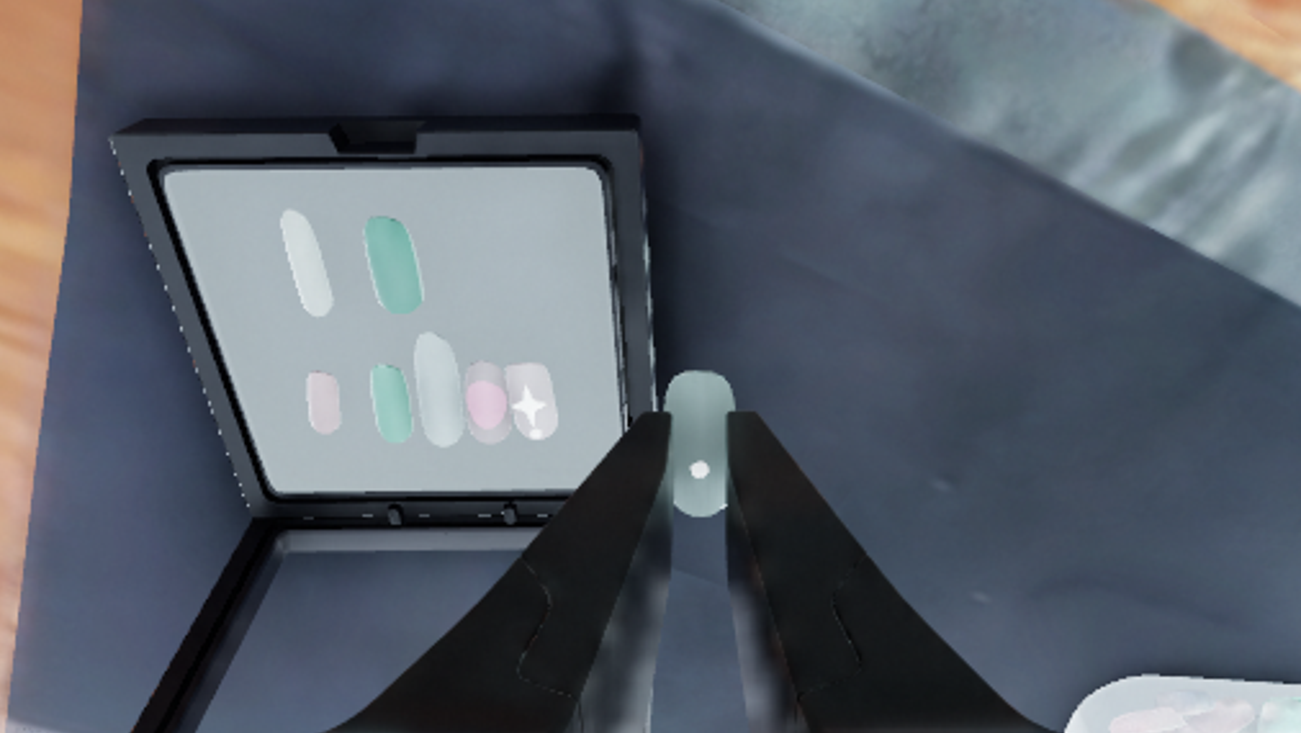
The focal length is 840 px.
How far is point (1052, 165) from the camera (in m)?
0.16
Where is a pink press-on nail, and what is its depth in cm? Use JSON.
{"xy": [487, 387], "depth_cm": 17.2}
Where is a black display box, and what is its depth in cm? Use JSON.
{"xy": [338, 525], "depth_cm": 19.1}
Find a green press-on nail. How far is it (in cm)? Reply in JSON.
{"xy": [384, 381], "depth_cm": 17.2}
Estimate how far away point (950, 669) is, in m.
0.07
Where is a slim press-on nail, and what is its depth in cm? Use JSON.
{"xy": [296, 235], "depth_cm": 15.5}
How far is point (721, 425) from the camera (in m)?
0.11
